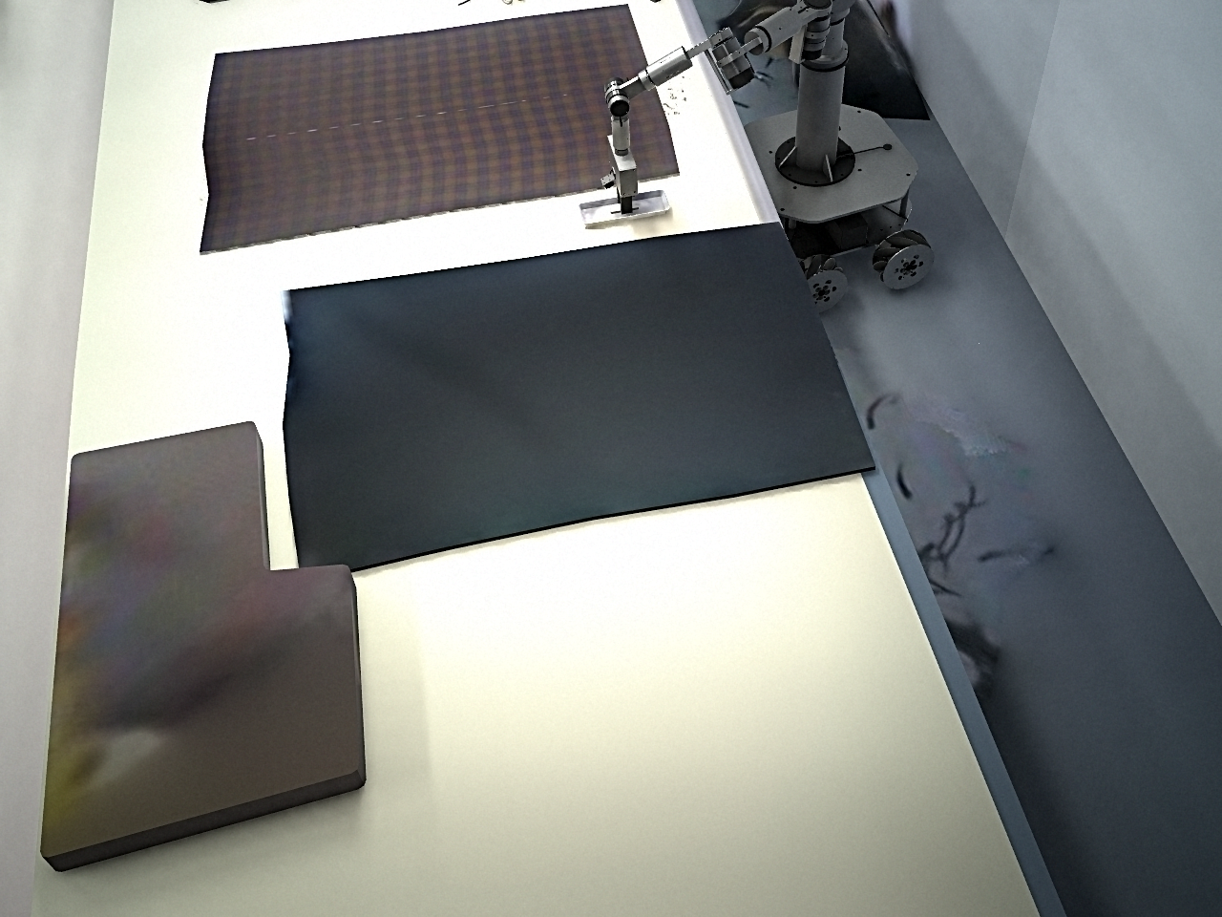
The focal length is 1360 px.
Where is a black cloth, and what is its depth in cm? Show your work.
Pixel: (734, 364)
Edge pixels: (283, 434), (834, 355)
Apparent size = √((834 - 283)² + (434 - 355)²) = 557 px
Real size ≈ 125.2 cm
Distance = focal length × real size / apparent size = 1360 × 125.2 / 557 = 305.7 cm
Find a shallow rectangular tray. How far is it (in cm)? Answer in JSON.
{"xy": [656, 202], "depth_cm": 346.8}
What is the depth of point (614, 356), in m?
3.117
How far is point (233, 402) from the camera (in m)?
3.106
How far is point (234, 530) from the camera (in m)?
2.790
